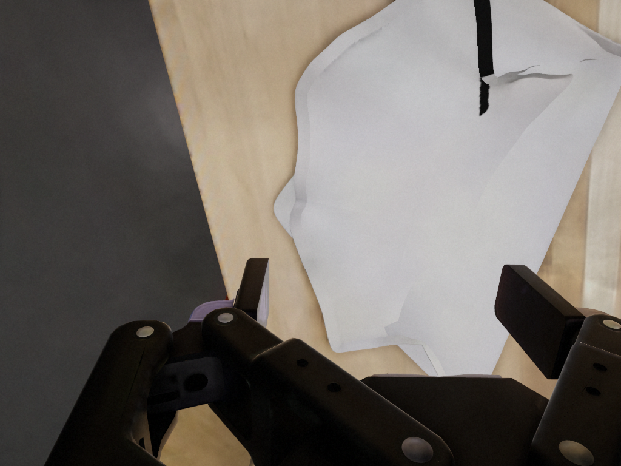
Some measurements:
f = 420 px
### Find the distance between the spot at pixel <181, 224> and the spot at pixel <188, 175>. Measure in centimeters. Leave out the unit.
17.6

### whats closer to the camera the spot at pixel <188, 175> or the spot at pixel <231, 40>
spot at pixel <231, 40>

### Which one is closer to the lens, the spot at pixel <96, 342> or the spot at pixel <388, 199>, in this image?
spot at pixel <388, 199>

